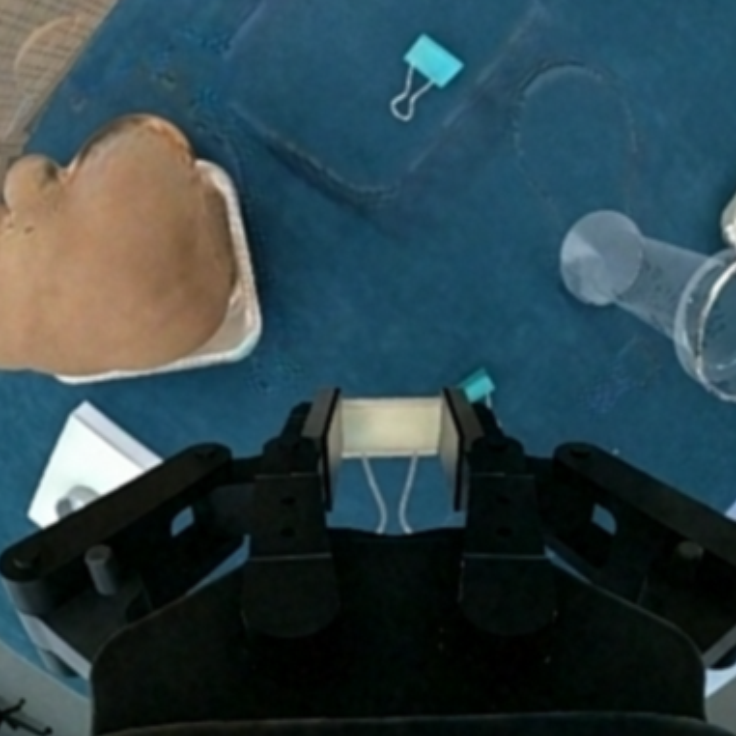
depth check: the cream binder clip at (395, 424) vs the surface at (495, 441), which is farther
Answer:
cream binder clip at (395, 424)
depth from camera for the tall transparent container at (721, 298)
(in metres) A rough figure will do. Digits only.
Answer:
0.21
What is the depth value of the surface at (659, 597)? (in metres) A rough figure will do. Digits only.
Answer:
0.07
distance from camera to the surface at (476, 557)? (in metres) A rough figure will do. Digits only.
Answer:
0.07
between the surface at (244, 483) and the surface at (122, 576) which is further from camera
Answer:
surface at (244, 483)
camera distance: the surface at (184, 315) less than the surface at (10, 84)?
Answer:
Yes
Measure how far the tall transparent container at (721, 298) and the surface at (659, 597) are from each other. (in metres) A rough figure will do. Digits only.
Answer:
0.21
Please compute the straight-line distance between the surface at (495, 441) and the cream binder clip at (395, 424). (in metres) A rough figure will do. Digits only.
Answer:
0.05
